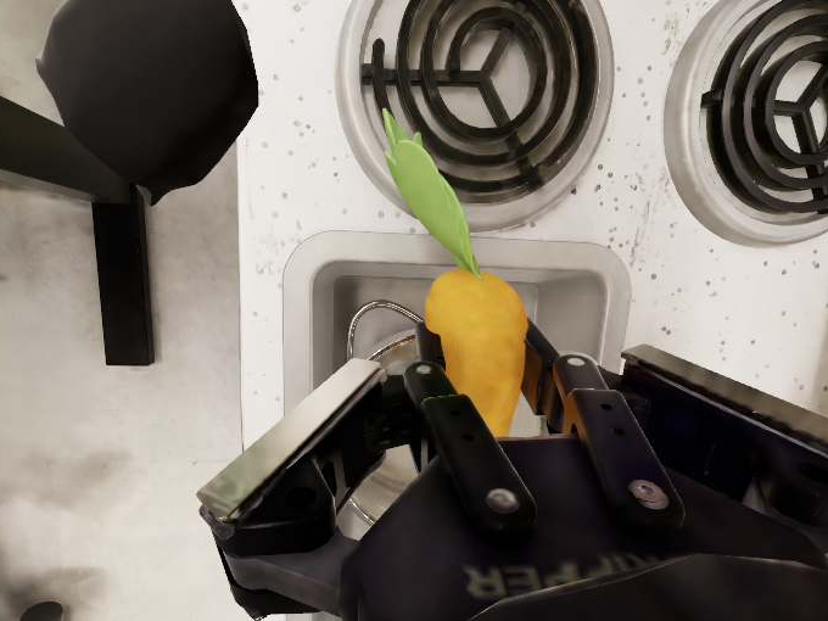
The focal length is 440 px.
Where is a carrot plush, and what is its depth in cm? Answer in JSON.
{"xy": [465, 303], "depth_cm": 14.9}
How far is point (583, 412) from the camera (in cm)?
9.9
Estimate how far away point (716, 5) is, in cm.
21.7
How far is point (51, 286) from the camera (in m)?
0.729
